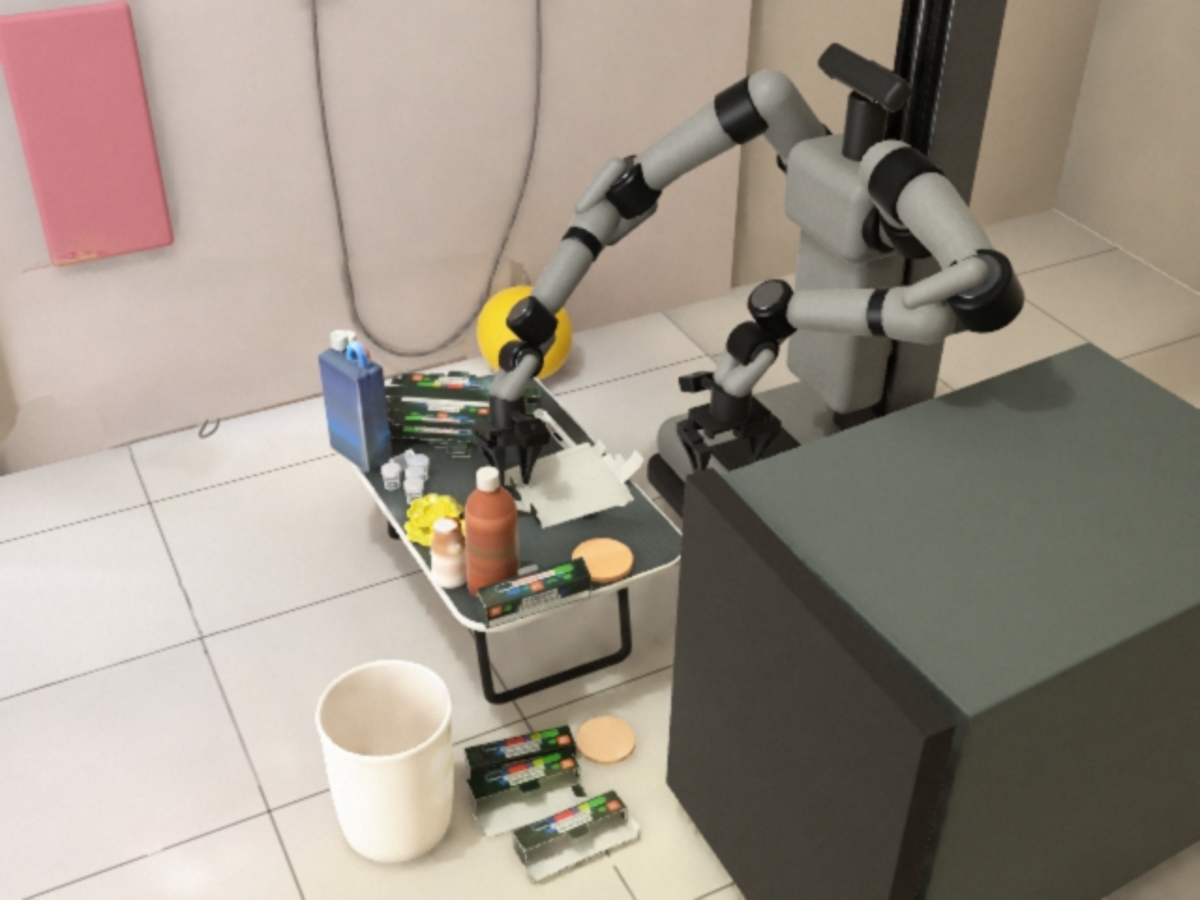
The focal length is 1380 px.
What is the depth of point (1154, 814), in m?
1.759
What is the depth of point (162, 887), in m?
1.873
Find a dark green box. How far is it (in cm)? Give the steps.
Pixel: (589, 827)
Edges: (519, 858), (627, 811)
Size in pixels = √((627 − 519)² + (858 − 811)²) = 118 px
Real size ≈ 17.0 cm
Distance = focal length × real size ÷ size in pixels = 1380 × 17.0 ÷ 118 = 198.8 cm
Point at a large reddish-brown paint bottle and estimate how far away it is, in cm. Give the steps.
Pixel: (499, 529)
Edges: (465, 542), (518, 539)
Size in pixels = √((518 − 465)² + (542 − 539)²) = 53 px
Real size ≈ 7.5 cm
Distance = focal length × real size ÷ size in pixels = 1380 × 7.5 ÷ 53 = 195.3 cm
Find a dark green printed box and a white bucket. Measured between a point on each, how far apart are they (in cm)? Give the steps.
Dark green printed box: pixel (494, 602), depth ≈ 190.7 cm
White bucket: pixel (377, 713), depth ≈ 195.6 cm
Gap in the image plane ≈ 23.4 cm
Depth gap = 195.6 − 190.7 = 4.9 cm
Distance = √(gap in the image plane² + depth gap²) = √(23.4² + 4.9²) = 23.9 cm
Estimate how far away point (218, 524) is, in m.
2.509
